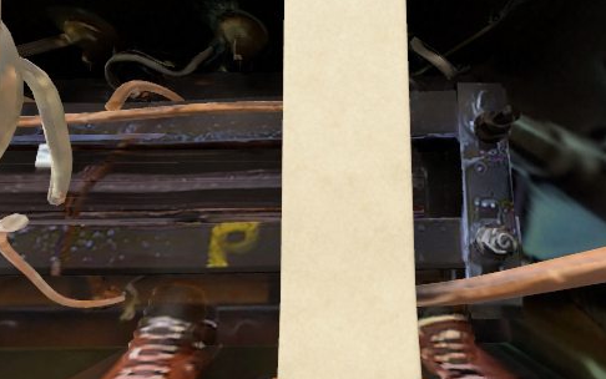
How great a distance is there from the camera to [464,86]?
20.4 cm

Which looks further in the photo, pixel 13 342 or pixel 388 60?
pixel 13 342

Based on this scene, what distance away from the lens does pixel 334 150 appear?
92mm

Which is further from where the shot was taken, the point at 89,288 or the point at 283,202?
the point at 89,288

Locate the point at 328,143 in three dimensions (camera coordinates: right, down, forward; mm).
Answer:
(11, -17, 93)

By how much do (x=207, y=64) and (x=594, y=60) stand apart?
31.1 cm

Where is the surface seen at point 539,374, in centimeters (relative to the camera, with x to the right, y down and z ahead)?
(17.1, 13.2, 17.2)

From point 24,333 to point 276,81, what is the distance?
13.07 inches

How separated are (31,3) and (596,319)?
0.438 meters

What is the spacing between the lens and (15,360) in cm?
26.6

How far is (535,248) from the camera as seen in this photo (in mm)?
178

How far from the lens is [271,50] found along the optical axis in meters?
0.251

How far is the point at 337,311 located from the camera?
8.8 cm

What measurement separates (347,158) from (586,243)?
6.65 inches

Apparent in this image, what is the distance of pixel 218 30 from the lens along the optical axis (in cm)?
22.9

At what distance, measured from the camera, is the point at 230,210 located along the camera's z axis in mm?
226

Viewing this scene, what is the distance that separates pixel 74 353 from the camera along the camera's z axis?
0.269m

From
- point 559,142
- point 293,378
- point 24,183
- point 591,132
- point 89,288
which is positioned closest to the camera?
point 293,378

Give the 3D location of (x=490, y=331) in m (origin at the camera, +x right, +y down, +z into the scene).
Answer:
(0.172, 0.127, 0.221)

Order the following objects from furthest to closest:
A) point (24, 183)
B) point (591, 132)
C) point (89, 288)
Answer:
point (89, 288), point (24, 183), point (591, 132)

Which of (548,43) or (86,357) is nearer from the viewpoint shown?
(548,43)

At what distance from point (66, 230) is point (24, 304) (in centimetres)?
10.8

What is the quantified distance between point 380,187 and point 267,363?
0.638 feet
